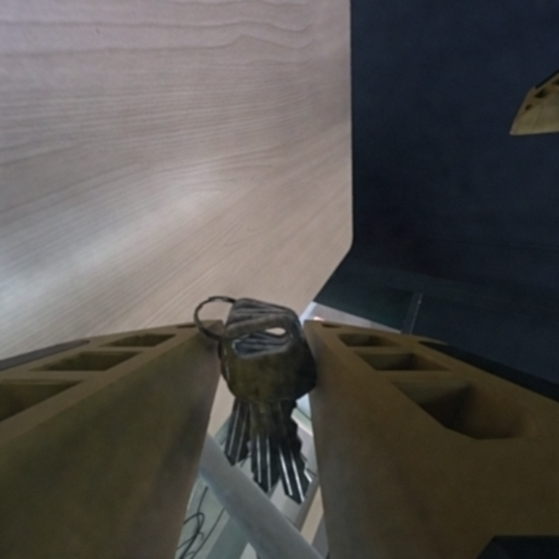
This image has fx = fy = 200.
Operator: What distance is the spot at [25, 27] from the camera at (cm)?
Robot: 10
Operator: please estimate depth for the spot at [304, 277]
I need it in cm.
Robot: 38
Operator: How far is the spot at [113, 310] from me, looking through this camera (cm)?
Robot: 16
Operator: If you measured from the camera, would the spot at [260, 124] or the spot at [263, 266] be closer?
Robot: spot at [260, 124]
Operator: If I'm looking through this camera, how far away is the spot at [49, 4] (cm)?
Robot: 10
